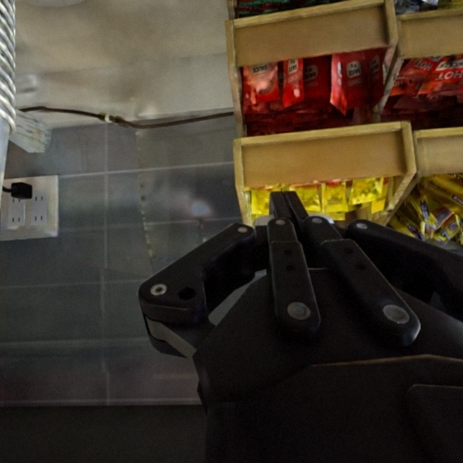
Query: tcp to the spot at pixel column 374, row 113 along the approach axis, how far
Result: 185 mm
Query: would 600 mm of forward travel leave the gripper short of the spot at pixel column 171, row 224
Result: No
Query: I'm trying to aim at the spot at pixel column 374, row 113 — tell me the sideways and up/down shift.
Result: Right 134 mm, up 28 mm
Query: how much left or right till im lined up with the spot at pixel column 171, row 224
Result: Left 140 mm
